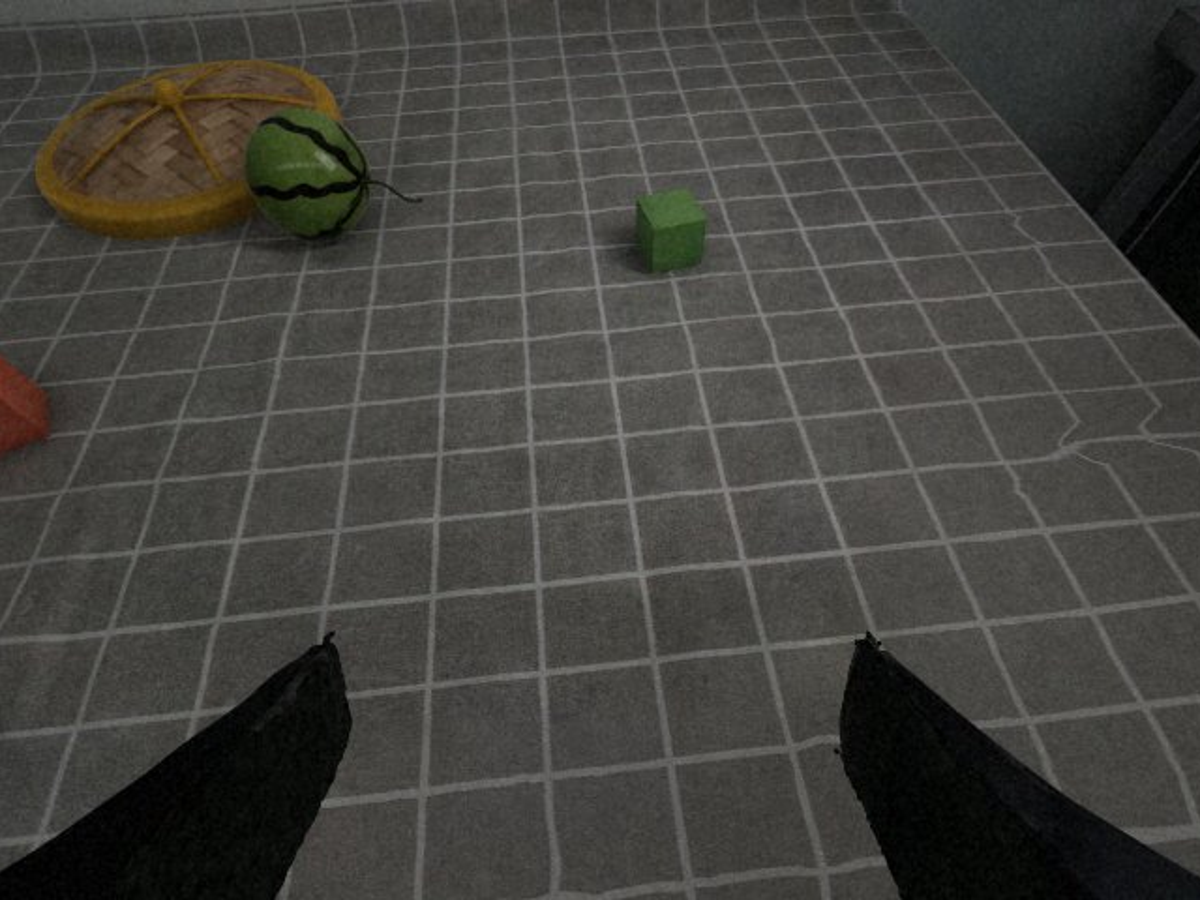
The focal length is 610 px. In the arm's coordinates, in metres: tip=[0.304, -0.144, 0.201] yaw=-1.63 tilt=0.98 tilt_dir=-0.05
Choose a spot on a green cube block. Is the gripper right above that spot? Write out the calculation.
Green cube block: at (657, 224)
Spot straight below the gripper: (604, 771)
Offset right in the image ≈ 0.035 m
Offset up in the image ≈ 0.288 m
Image right, in the arm's axes = (cos(yaw), sin(yaw)) = (cos(-1.63), sin(-1.63)) = (-0.059, -0.998)
Image up, in the arm's axes = (-sin(yaw), cos(yaw)) = (0.998, -0.059)
Move = offset right × image right + offset up × image up = 0.035 × (-0.059, -0.998) + 0.288 × (0.998, -0.059) = (0.285, -0.052) m
Goal = tip + move = (0.304, -0.144) + (0.285, -0.052) = (0.589, -0.196) m
Length of the move = √(0.285² + (-0.052)²) = 0.290 m
Lined up (within 0.02 m)? 0.290 ≥ 0.02, so no
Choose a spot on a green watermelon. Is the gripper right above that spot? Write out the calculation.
Green watermelon: at (312, 182)
Spot straight below the gripper: (604, 771)
Offset right in the image ≈ -0.173 m
Offset up in the image ≈ 0.311 m
Image right, in the arm's axes = (cos(yaw), sin(yaw)) = (cos(-1.63), sin(-1.63)) = (-0.059, -0.998)
Image up, in the arm's axes = (-sin(yaw), cos(yaw)) = (0.998, -0.059)
Move = offset right × image right + offset up × image up = -0.173 × (-0.059, -0.998) + 0.311 × (0.998, -0.059) = (0.321, 0.154) m
Goal = tip + move = (0.304, -0.144) + (0.321, 0.154) = (0.625, 0.010) m
Length of the move = √(0.321² + 0.154²) = 0.356 m
Lined up (within 0.02 m)? 0.356 ≥ 0.02, so no
